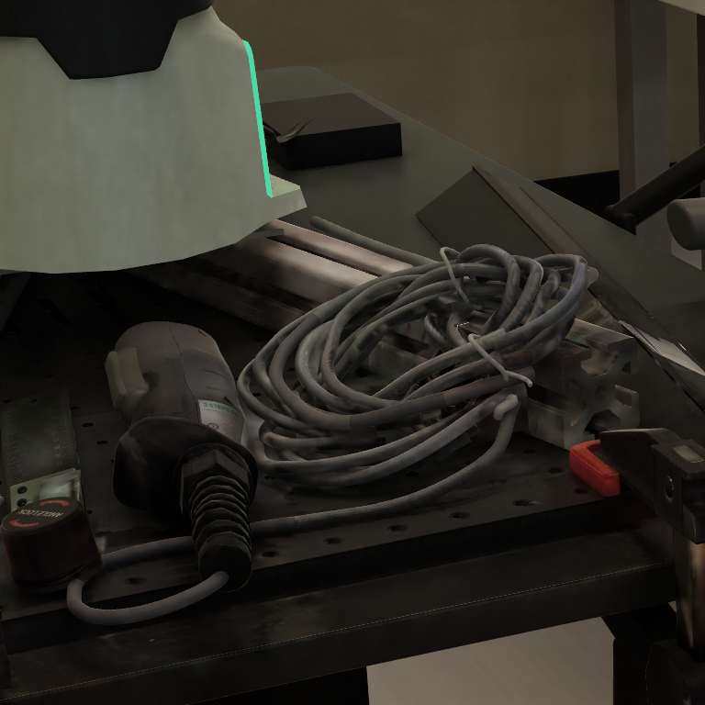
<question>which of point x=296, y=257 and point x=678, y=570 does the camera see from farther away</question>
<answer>Point x=296, y=257</answer>
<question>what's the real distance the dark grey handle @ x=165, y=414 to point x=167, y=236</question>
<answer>~149mm</answer>
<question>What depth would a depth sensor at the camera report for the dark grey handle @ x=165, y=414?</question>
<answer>~937mm</answer>
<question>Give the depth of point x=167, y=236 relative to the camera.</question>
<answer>~1065mm</answer>
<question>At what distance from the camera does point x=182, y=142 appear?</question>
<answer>~1069mm</answer>
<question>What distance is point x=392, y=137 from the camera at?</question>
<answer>~1512mm</answer>
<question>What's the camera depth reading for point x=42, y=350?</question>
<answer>~1140mm</answer>
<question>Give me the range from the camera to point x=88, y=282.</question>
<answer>~1249mm</answer>
